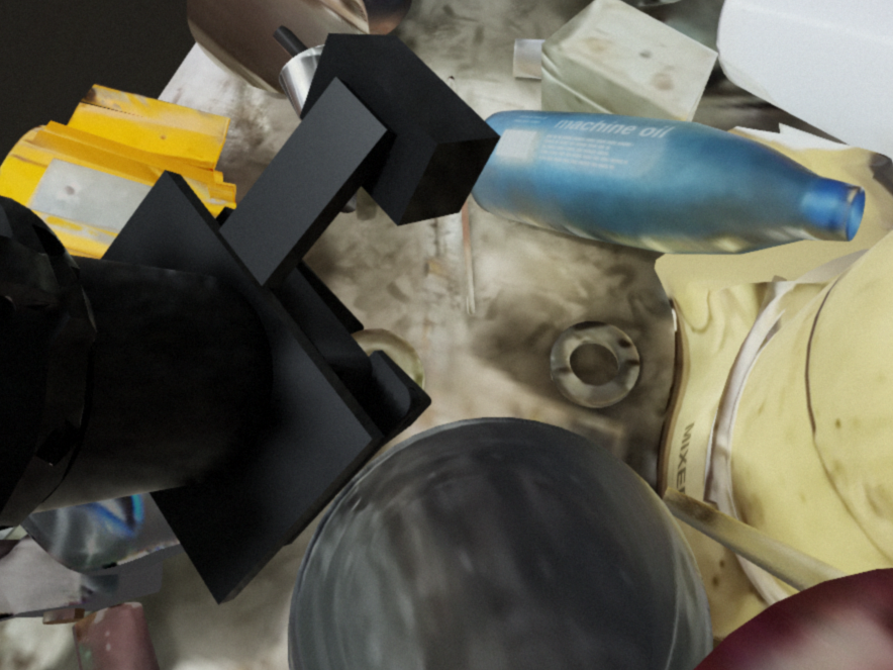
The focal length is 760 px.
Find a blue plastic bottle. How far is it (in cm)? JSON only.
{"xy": [606, 199], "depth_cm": 46.9}
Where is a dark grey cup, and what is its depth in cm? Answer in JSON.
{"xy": [455, 578], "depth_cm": 33.9}
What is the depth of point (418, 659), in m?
0.326
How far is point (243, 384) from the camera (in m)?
0.188
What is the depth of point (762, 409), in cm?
36.5
